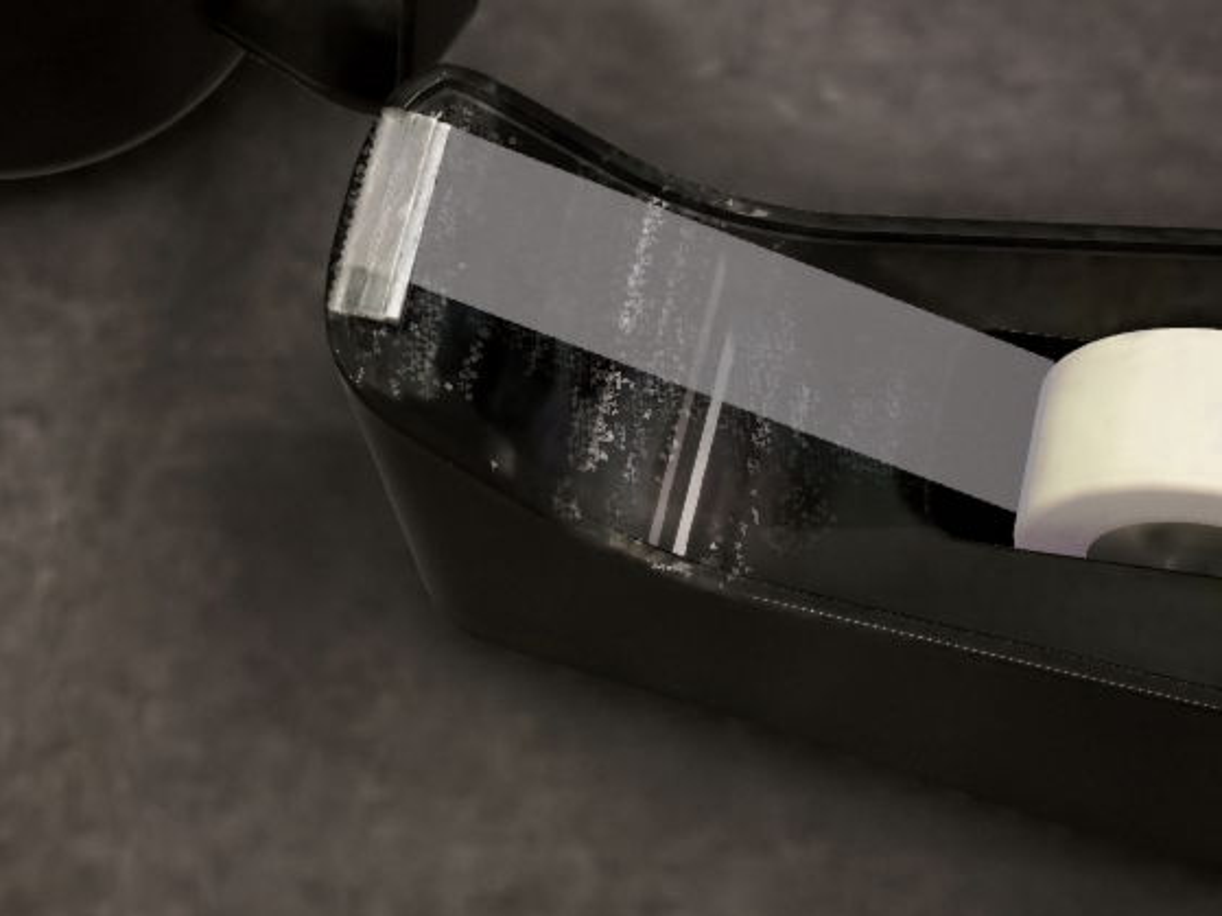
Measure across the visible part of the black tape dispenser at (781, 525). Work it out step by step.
True span ≈ 6.1 cm
Edges: (740, 720), (849, 214)
Span in the image = sqrt((849 - 740)^2 + (720 - 214)^2) = 518 px
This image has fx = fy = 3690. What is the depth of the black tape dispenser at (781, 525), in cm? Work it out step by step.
Depth = focal length * true span / span in the image = 3690 * 6.1 / 518 = 43.5 cm
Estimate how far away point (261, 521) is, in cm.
44.3
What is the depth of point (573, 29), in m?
0.476
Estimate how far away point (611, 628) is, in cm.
42.2
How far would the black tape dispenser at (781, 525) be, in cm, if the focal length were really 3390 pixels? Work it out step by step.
Depth = focal length * true span / span in the image = 3390 * 6.1 / 518 = 39.9 cm
